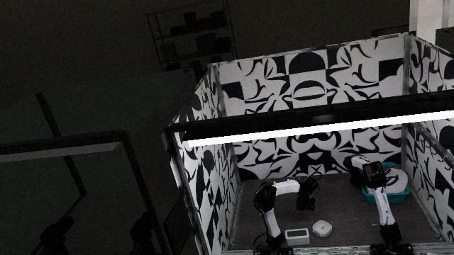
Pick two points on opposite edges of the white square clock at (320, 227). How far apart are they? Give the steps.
True span: about 9.7 cm
Opposite edges: (316, 222), (328, 235)
Span in pixels = sqrt((328 - 316)^2 + (235 - 222)^2) = 18 px
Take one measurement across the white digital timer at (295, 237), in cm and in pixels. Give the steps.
True span: about 13.0 cm
Opposite edges: (285, 238), (309, 236)
Span in pixels = sqrt((309 - 285)^2 + (238 - 236)^2) = 24 px
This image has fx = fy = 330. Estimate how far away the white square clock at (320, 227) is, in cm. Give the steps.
Depth = focal length * true span / span in pixels = 330 * 9.7 / 18 = 177.8 cm
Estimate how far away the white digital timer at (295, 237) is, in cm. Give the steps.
Depth = focal length * true span / span in pixels = 330 * 13.0 / 24 = 178.8 cm
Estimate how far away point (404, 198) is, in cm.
206.9
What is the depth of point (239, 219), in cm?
219.4
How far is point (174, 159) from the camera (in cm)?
135.9
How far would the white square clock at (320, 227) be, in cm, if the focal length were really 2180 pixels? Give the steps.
Depth = focal length * true span / span in pixels = 2180 * 9.7 / 18 = 1174.8 cm
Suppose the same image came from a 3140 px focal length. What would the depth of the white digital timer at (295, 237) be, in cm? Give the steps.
Depth = focal length * true span / span in pixels = 3140 * 13.0 / 24 = 1700.8 cm
